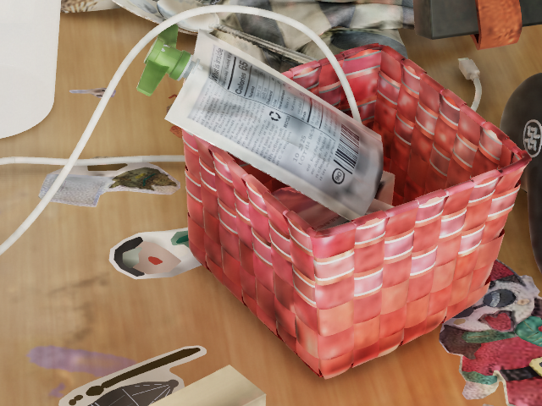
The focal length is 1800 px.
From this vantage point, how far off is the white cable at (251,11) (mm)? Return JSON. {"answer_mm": 907}
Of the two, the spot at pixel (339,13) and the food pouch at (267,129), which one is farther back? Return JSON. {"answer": "spot at pixel (339,13)"}
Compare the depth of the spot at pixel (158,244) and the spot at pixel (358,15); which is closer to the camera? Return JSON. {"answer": "spot at pixel (158,244)"}
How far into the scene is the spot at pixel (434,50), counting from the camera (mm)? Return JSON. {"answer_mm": 1115}
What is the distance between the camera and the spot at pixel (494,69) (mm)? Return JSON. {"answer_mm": 1098}
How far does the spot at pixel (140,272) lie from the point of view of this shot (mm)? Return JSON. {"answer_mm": 915}
